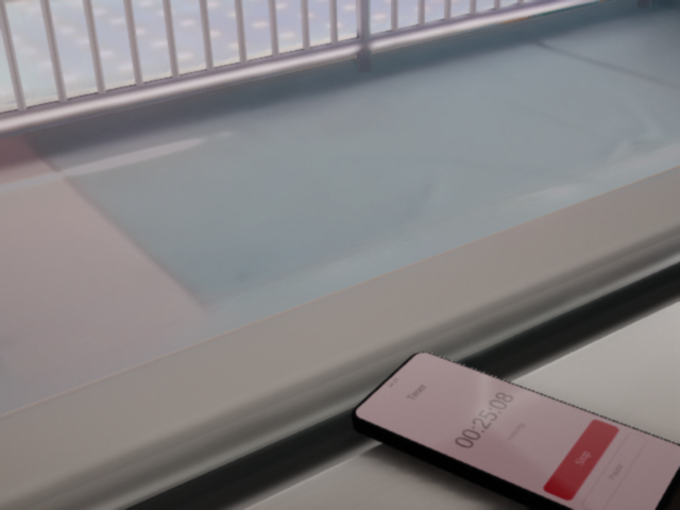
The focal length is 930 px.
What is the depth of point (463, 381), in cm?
51.0
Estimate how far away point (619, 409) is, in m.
0.50
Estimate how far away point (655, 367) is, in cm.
53.4
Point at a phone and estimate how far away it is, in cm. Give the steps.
Position in the image: (509, 445)
Edge pixels: (373, 391), (672, 500)
Apparent size = √((672 - 373)² + (500 - 391)²) = 318 px
Physical size ≈ 15.9 cm
Depth = focal length × physical size / apparent size = 930 × 15.9 / 318 = 46.5 cm
